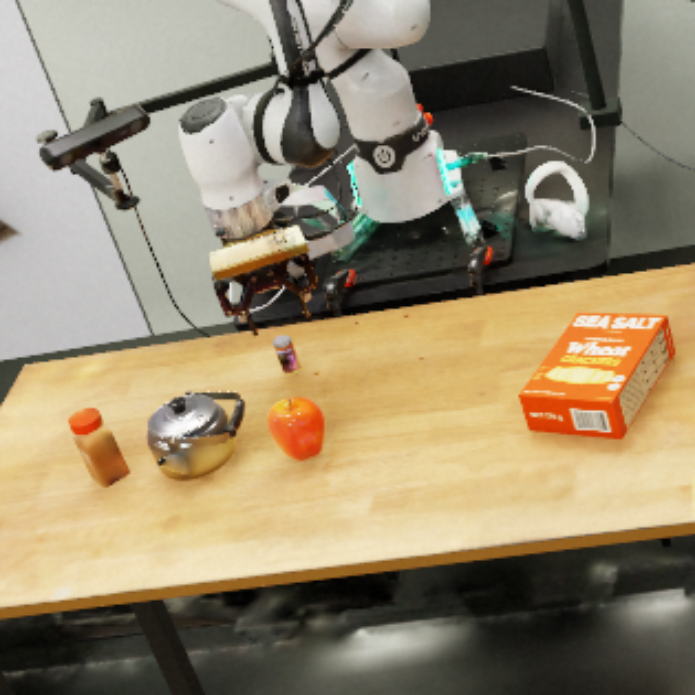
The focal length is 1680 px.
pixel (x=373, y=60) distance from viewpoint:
8.5 feet
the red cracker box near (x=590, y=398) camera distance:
6.9 feet
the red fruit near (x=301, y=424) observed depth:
7.3 feet
